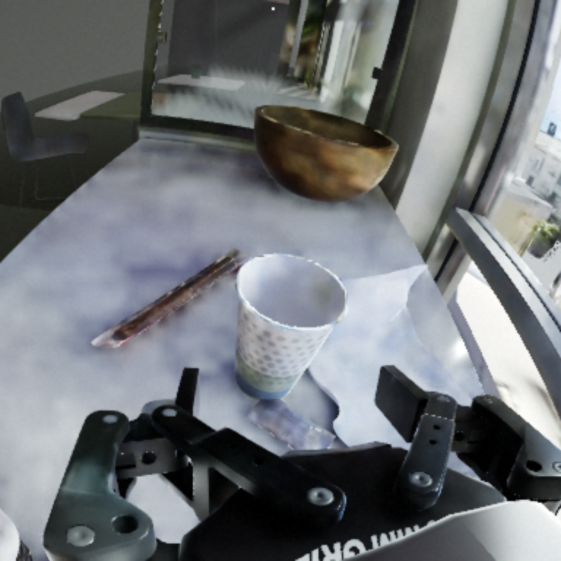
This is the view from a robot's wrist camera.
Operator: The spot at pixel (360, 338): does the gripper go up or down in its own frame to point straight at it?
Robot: down
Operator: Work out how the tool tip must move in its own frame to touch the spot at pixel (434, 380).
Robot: 204 millimeters to the right, 91 millimeters down, 146 millimeters forward
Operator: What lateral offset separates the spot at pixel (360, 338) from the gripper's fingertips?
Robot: 118 millimeters to the right
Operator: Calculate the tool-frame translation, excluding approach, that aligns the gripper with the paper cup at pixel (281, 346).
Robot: 10 millimeters to the right, 12 millimeters down
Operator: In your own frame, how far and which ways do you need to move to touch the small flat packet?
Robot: 25 millimeters to the right, 93 millimeters down, 105 millimeters forward
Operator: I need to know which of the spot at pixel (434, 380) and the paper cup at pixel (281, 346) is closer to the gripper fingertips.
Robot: the paper cup
